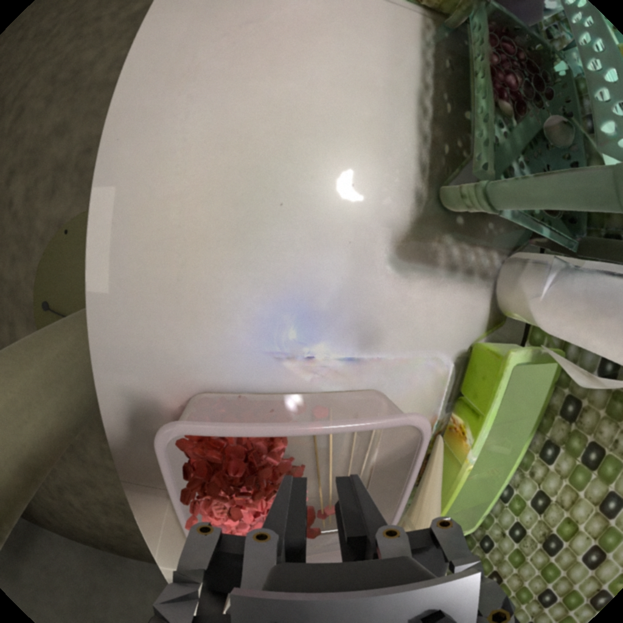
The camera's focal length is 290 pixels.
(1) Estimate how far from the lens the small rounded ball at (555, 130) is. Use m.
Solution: Looks like 0.192 m.
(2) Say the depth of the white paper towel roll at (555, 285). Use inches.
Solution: 7.8 in.
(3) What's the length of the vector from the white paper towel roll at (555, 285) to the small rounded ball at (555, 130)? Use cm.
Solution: 18.6 cm
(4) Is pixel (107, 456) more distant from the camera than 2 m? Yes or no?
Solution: No.
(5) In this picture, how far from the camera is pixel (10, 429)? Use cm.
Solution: Pixel (10, 429) sits about 14.3 cm away.
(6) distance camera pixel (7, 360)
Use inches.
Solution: I'd estimate 7.3 in.
